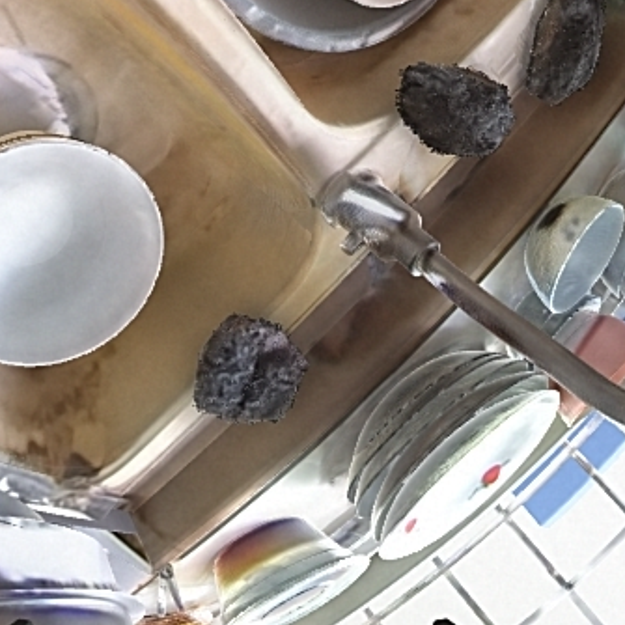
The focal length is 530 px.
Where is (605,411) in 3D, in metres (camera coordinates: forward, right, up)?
(0.246, 0.155, -0.053)

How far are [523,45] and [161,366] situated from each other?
16.04 inches

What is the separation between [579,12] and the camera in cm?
34.5

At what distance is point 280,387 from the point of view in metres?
0.390

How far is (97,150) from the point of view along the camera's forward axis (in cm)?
27.9

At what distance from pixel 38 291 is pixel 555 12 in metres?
0.466

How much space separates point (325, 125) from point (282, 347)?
0.160 m

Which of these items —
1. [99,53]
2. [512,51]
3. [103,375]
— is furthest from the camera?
[103,375]

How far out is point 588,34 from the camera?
352 millimetres

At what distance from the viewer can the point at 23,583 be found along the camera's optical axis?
255 millimetres

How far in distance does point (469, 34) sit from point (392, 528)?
1.232ft

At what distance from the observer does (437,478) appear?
0.356m

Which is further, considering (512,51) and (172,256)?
(172,256)

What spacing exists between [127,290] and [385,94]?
0.240 m

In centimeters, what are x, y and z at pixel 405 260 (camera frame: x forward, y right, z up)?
(33.4, 6.0, 3.3)

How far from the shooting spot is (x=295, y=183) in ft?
1.188

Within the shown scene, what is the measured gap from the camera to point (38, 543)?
0.289 metres

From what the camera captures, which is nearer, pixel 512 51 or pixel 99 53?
pixel 99 53

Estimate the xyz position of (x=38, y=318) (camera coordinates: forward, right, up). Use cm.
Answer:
(35.1, -20.1, -0.6)

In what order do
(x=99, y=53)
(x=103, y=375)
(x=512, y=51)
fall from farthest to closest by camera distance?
(x=103, y=375), (x=512, y=51), (x=99, y=53)

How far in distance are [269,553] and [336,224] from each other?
301 millimetres

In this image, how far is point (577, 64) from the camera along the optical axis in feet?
1.187

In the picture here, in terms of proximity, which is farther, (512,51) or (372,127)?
(512,51)
